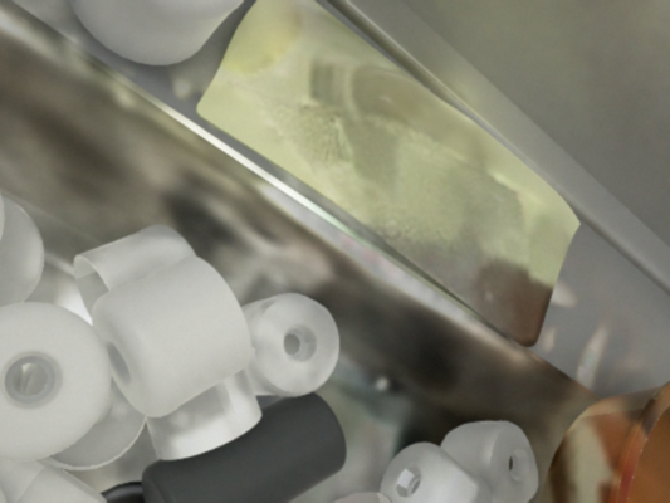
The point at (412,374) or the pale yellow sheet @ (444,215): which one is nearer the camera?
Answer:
the pale yellow sheet @ (444,215)
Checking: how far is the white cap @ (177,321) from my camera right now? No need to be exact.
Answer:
24 cm
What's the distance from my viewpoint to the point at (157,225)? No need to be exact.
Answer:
31 cm
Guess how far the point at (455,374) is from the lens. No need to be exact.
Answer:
39 cm
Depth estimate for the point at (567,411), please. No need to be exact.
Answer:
38 cm
